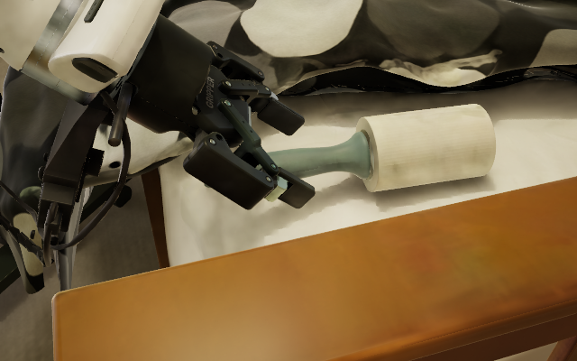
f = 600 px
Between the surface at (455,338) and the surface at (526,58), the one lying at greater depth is the surface at (526,58).
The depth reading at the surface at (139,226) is 150.3 cm.
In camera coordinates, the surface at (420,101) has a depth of 59.8 cm.
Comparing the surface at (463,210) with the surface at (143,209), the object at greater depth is the surface at (143,209).
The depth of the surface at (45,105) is 68.1 cm.
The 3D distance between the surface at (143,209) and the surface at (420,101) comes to 108.4 cm.
